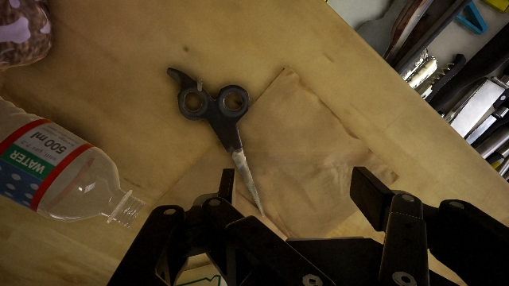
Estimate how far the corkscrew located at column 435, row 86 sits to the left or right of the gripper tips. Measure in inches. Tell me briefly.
10.7 inches right, approximately.
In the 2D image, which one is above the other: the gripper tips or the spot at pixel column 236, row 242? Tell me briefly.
In the 2D image, the gripper tips are above the spot at pixel column 236, row 242.
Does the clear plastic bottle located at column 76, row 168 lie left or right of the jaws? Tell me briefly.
Pretty sure it's left.
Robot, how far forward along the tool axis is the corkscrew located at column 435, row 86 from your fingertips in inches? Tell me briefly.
It's 9.7 inches.
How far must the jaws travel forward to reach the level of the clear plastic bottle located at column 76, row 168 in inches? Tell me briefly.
That'd be 1.2 inches.
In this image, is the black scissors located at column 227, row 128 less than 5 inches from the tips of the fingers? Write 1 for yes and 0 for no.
1
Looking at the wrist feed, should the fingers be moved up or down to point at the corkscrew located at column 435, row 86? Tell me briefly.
Direction: up.
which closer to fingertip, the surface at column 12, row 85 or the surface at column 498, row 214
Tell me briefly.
The surface at column 12, row 85, it's closer.
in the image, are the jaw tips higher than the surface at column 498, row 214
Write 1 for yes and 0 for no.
1.
